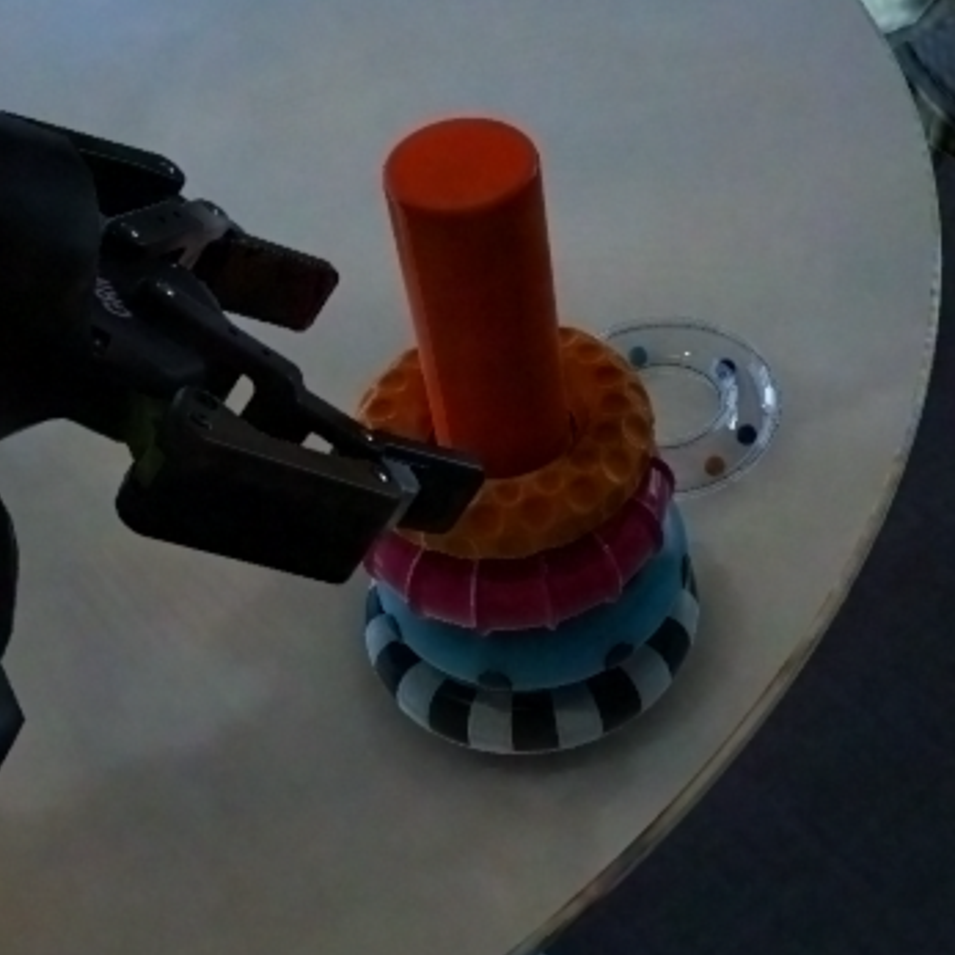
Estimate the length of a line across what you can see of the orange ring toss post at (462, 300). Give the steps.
Real size ≈ 3.8 cm
Edges: (410, 306), (552, 290)
Size in pixels = √((552 − 410)² + (306 − 290)²) = 143 px
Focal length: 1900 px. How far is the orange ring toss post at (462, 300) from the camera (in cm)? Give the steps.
Distance from the camera = focal length × real size ÷ size in pixels = 1900 × 3.8 ÷ 143 = 50.5 cm
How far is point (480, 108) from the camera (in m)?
0.826
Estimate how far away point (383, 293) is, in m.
0.744
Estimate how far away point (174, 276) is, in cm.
47.2
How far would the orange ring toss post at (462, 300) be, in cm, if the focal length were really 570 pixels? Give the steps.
Distance from the camera = focal length × real size ÷ size in pixels = 570 × 3.8 ÷ 143 = 15.1 cm
